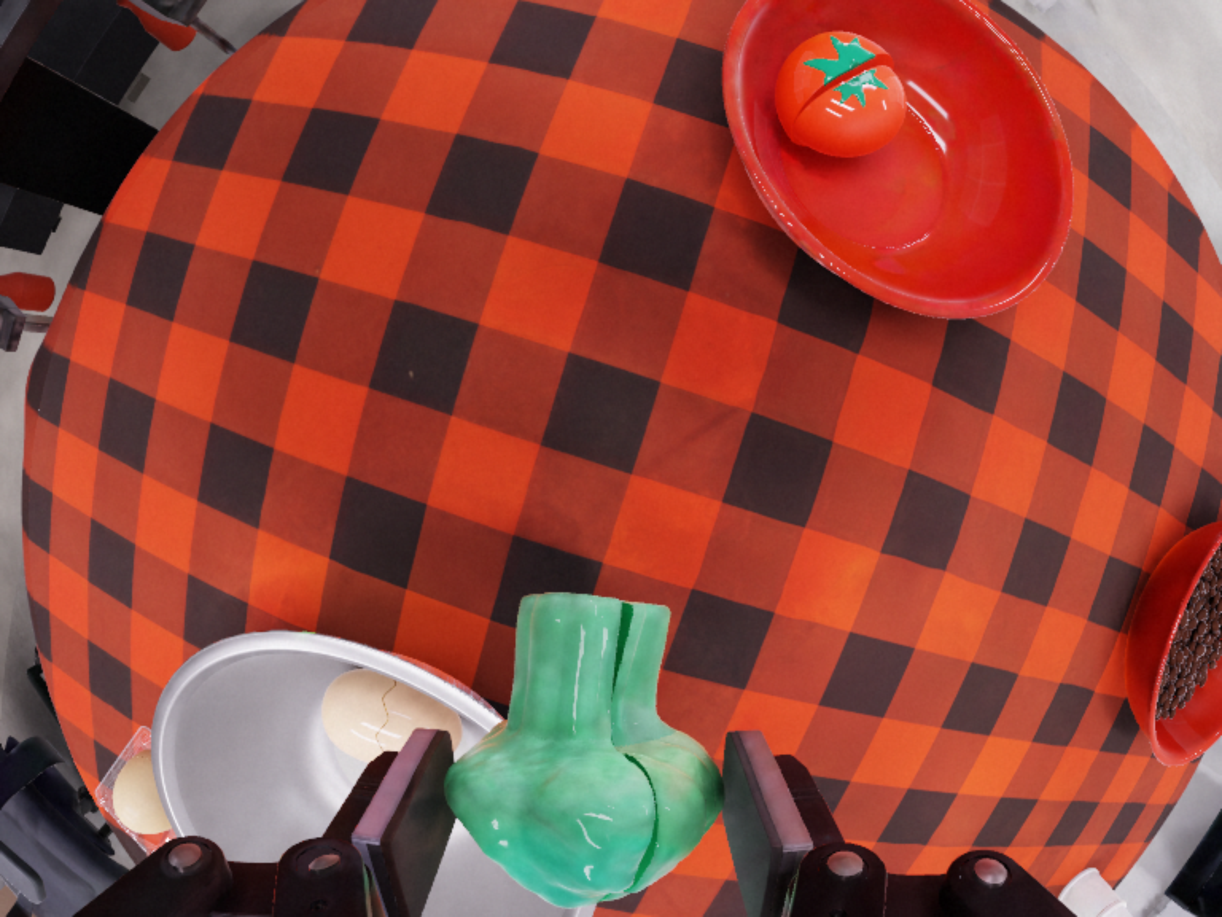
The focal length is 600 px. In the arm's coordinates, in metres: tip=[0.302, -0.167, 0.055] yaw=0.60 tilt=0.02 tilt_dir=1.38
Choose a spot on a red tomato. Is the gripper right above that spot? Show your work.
Red tomato: at (831, 75)
Spot straight below the gripper: (589, 731)
Offset right in the picture ≈ 0.091 m
Offset up in the picture ≈ 0.201 m
Picture right, in the arm's axes = (cos(yaw), sin(yaw)) = (cos(0.60), sin(0.60)) = (0.825, 0.565)
Picture up, in the arm's axes = (-sin(yaw), cos(yaw)) = (-0.565, 0.825)
Move = offset right × picture right + offset up × picture up = 0.091 × (0.825, 0.565) + 0.201 × (-0.565, 0.825) = (-0.038, 0.217) m
Target = tip + move = (0.302, -0.167) + (-0.038, 0.217) = (0.264, 0.050) m
Distance to move = √((-0.038)² + 0.217²) = 0.220 m
Lined up (within 0.02 m)? 0.220 ≥ 0.02, so no
